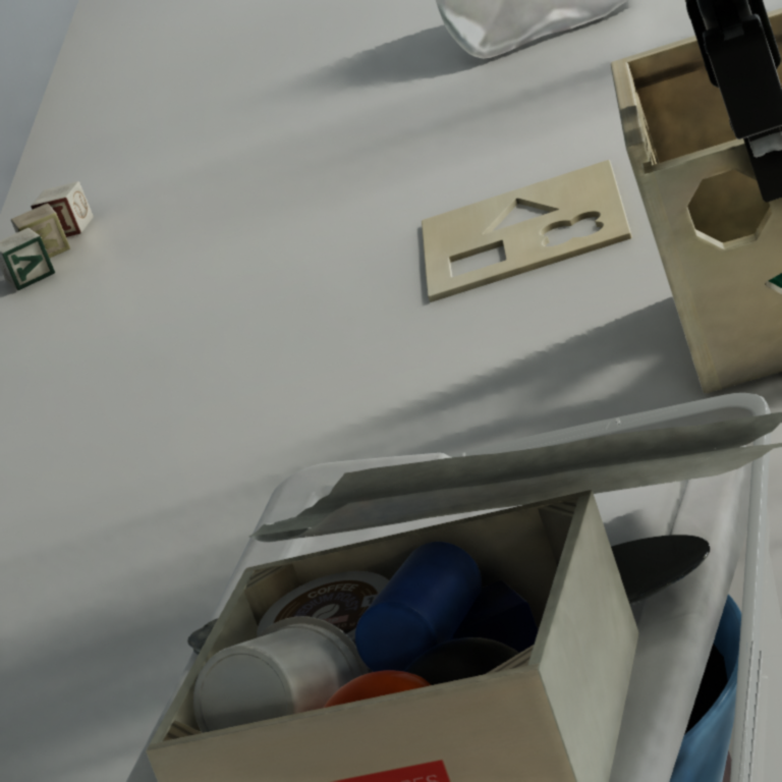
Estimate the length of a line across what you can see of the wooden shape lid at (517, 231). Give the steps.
Real span ≈ 12.7 cm
Opposite edges: (424, 261), (621, 198)
Span in the image = √((621 − 424)² + (261 − 198)²) = 207 px
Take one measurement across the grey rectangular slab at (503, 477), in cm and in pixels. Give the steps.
Real span ≈ 16.7 cm
Opposite edges: (309, 507), (756, 439)
Span in the image = √((756 − 309)² + (507 − 439)²) = 452 px
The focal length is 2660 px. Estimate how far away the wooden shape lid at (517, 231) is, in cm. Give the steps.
Depth = focal length × real span / span in the image = 2660 × 12.7 / 207 = 163.2 cm
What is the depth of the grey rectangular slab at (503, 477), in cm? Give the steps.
Depth = focal length × real span / span in the image = 2660 × 16.7 / 452 = 98.3 cm
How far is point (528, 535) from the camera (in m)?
0.922
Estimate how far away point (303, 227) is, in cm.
178.8
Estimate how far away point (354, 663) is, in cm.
88.6
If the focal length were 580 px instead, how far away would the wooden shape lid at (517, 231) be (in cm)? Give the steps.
Depth = focal length × real span / span in the image = 580 × 12.7 / 207 = 35.6 cm
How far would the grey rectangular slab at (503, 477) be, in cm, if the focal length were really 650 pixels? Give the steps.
Depth = focal length × real span / span in the image = 650 × 16.7 / 452 = 24.0 cm
